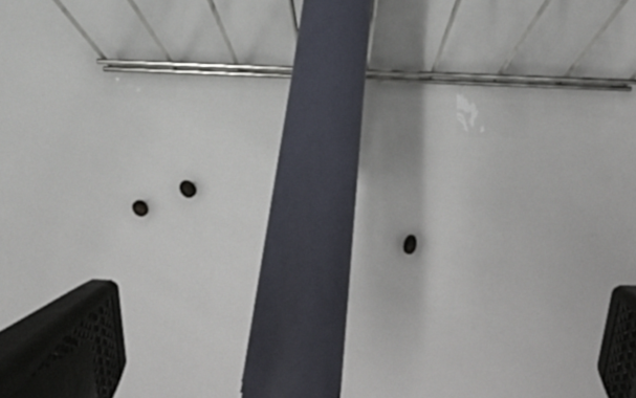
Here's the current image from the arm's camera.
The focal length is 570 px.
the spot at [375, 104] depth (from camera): 12.5 in
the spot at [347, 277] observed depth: 6.9 in
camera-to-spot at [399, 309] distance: 11.8 in
